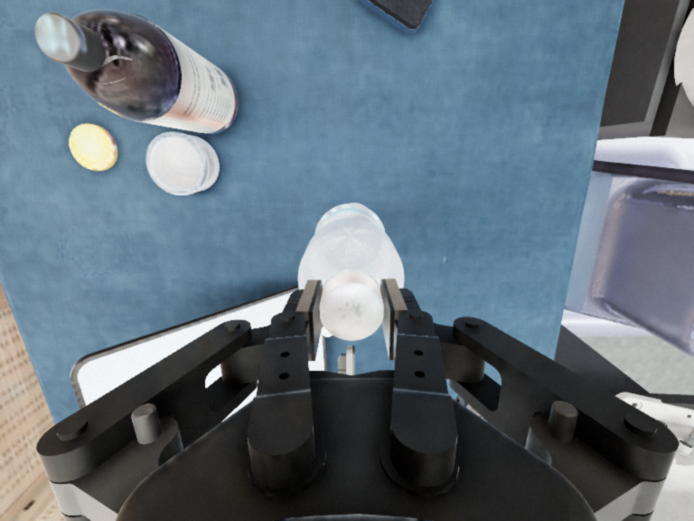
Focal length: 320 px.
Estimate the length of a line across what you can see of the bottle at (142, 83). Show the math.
Actual size ~ 6.6 cm
Opposite edges: (120, 116), (174, 38)
Size in the image = sqrt((174 - 120)**2 + (116 - 38)**2) = 95 px
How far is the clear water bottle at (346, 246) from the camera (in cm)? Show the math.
Actual size ~ 4.8 cm
Opposite edges: (307, 246), (393, 246)
Size in the image = 393 - 307 = 86 px
Distance from the camera = focal length * actual size / size in the image = 320 * 4.8 / 86 = 17.9 cm
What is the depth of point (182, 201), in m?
0.372
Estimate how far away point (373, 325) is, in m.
0.149
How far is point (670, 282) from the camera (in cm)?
43.1
